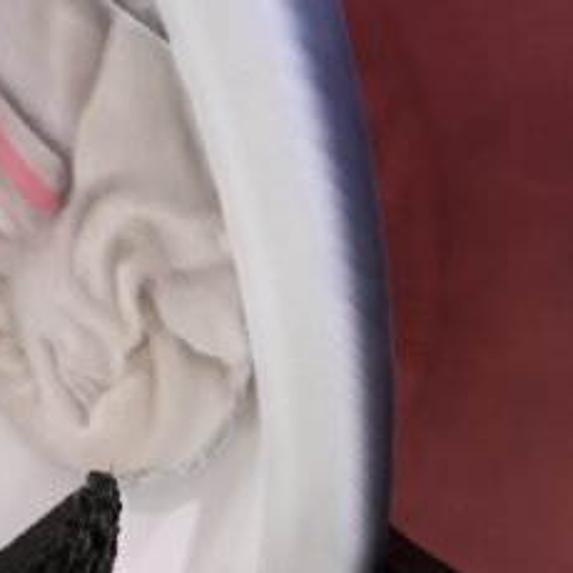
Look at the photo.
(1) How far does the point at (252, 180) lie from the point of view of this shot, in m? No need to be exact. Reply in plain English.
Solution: 0.05 meters or so.
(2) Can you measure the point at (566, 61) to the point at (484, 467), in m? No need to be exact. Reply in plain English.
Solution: About 0.09 meters apart.
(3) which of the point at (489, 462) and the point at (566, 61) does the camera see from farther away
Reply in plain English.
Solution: The point at (489, 462) is further.
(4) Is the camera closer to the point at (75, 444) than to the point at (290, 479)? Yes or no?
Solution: No.
